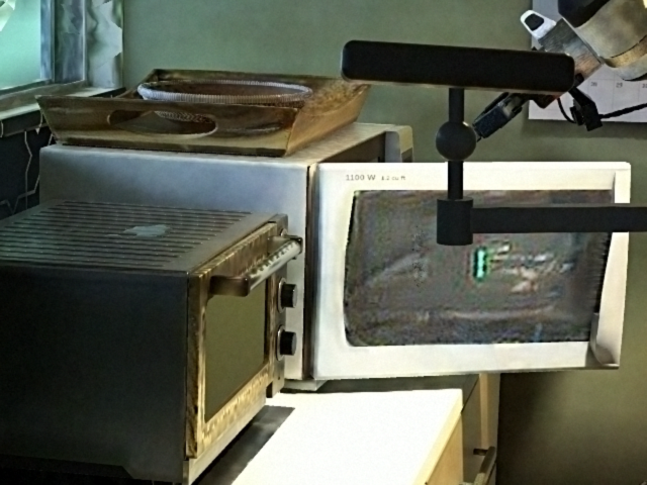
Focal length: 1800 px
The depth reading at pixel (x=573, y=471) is 9.7 ft.
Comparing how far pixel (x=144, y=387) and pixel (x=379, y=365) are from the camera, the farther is pixel (x=379, y=365).
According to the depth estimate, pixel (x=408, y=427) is 7.3 ft from the camera.
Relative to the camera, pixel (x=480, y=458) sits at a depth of 8.9 ft.
